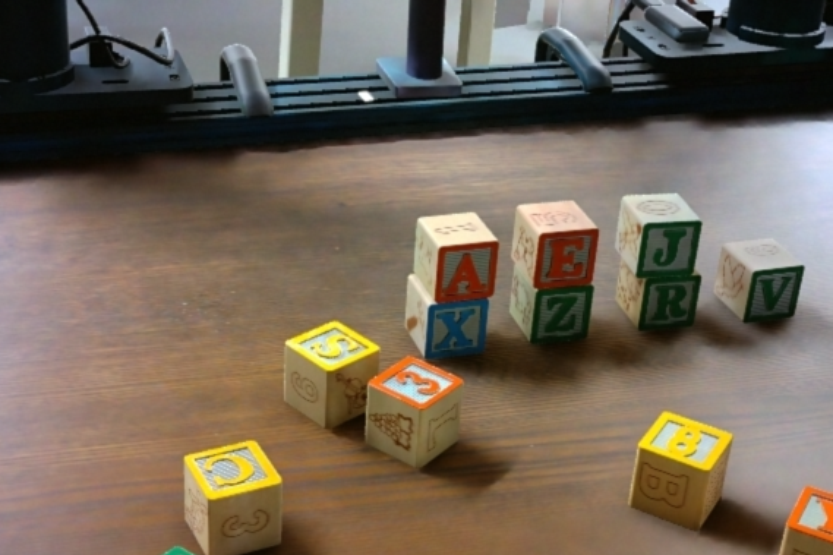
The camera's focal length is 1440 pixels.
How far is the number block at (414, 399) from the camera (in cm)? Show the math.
Real span ≈ 4.5 cm
Edge pixels: (408, 464), (418, 360)
Span in pixels = √((418 − 408)² + (464 − 360)²) = 104 px
Distance = focal length × real span ÷ span in pixels = 1440 × 4.5 ÷ 104 = 62.3 cm
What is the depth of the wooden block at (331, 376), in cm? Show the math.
Real span ≈ 4.9 cm
Edge pixels: (329, 428), (334, 322)
Span in pixels = √((334 − 329)² + (428 − 322)²) = 106 px
Distance = focal length × real span ÷ span in pixels = 1440 × 4.9 ÷ 106 = 66.6 cm
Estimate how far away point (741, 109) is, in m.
0.964
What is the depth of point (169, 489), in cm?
57.8
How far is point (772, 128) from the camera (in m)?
0.940
